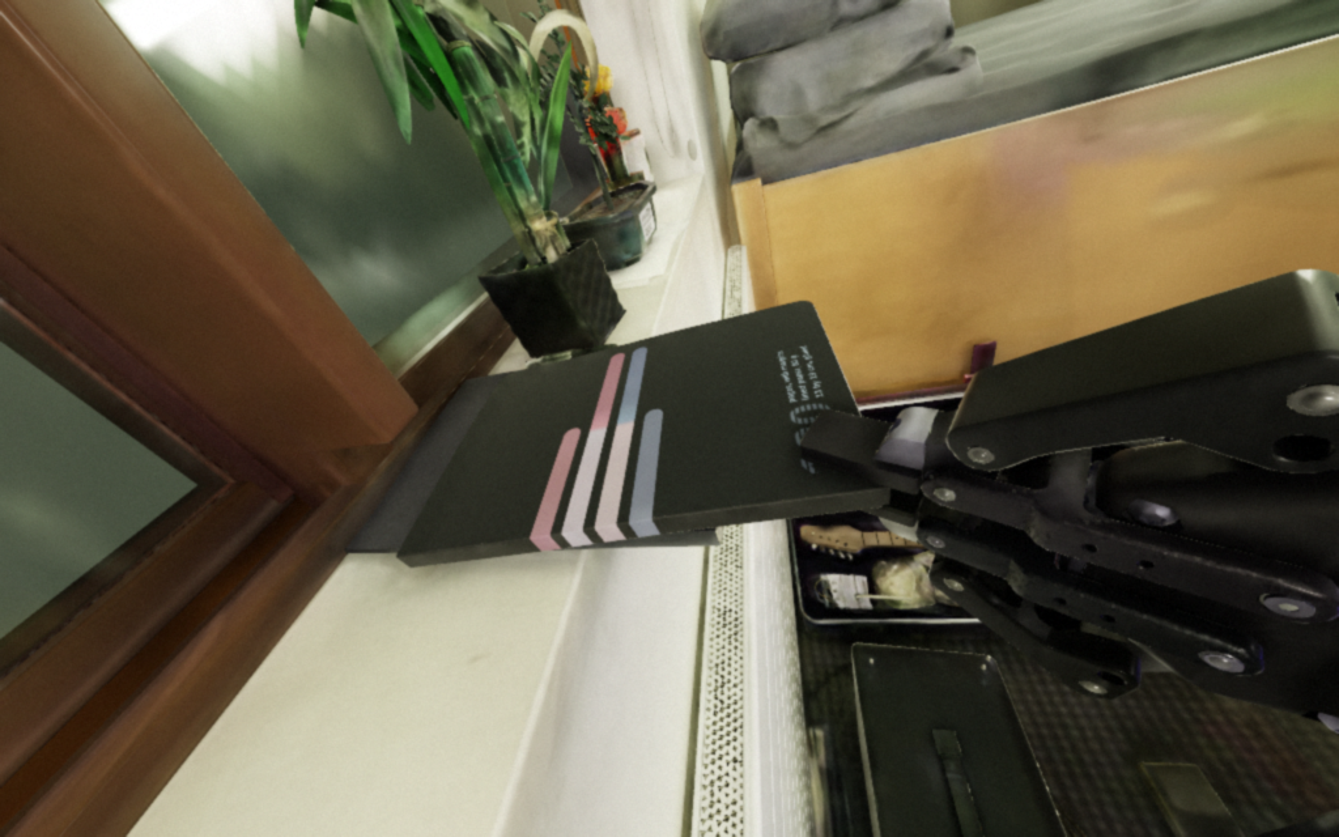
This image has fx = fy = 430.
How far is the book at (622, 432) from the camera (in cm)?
20.5
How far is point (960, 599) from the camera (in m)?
0.143
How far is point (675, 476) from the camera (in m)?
0.165
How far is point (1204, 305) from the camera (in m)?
0.082
